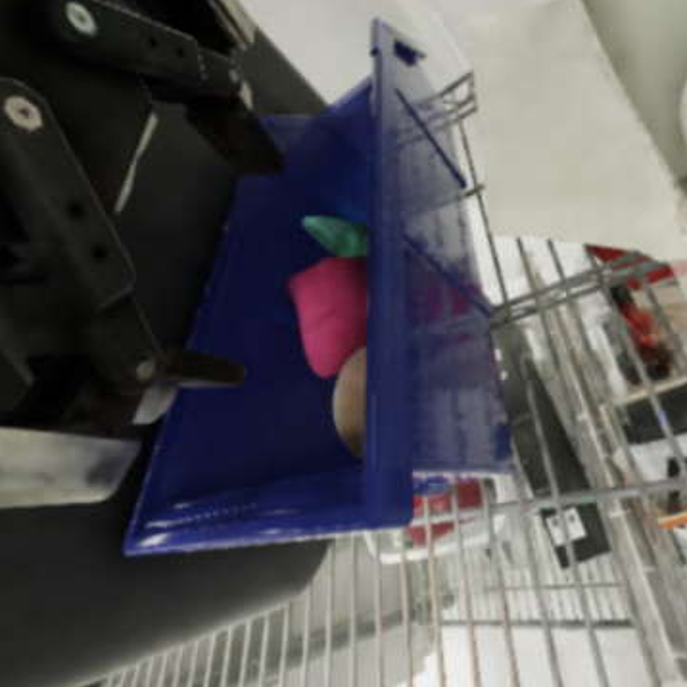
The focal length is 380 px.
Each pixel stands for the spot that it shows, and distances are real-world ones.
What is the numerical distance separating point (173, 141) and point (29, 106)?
21.4cm

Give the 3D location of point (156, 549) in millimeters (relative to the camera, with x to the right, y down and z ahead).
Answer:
(-58, 65, 175)

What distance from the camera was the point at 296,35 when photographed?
763 millimetres

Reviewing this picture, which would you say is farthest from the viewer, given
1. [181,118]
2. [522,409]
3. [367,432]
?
[522,409]

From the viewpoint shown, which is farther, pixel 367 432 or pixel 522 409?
pixel 522 409

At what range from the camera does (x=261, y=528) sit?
136mm

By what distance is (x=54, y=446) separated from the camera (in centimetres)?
8.7

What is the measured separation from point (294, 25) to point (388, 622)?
122.0 centimetres

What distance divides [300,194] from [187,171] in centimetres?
7.8

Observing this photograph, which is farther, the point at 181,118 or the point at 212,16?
the point at 181,118

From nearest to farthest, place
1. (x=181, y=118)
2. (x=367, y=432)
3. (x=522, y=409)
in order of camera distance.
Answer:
(x=367, y=432)
(x=181, y=118)
(x=522, y=409)

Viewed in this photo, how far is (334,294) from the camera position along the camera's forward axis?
9.02 inches

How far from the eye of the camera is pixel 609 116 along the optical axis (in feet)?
0.242

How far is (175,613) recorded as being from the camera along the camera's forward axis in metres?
0.230

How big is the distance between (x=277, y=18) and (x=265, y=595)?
985mm

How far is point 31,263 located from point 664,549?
0.776ft

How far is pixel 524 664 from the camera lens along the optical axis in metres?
0.834

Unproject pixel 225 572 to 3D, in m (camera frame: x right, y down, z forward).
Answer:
(-0.048, 0.104, 0.241)

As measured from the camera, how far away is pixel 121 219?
0.227m

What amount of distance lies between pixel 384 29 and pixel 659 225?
0.797ft

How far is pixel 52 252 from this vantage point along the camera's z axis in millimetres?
83

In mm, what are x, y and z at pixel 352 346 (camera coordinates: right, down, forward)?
(12, -5, 237)
